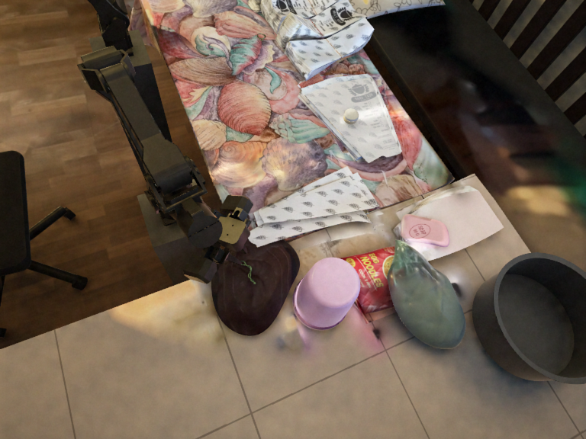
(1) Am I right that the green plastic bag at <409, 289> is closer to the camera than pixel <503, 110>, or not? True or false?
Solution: True.
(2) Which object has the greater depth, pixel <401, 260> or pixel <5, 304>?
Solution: Pixel <5, 304>.
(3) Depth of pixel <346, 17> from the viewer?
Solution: 48.4in.
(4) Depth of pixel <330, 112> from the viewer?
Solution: 42.8in.
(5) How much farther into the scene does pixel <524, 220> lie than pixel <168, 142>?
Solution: 33.1in.
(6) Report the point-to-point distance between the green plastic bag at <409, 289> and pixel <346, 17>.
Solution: 34.5in.
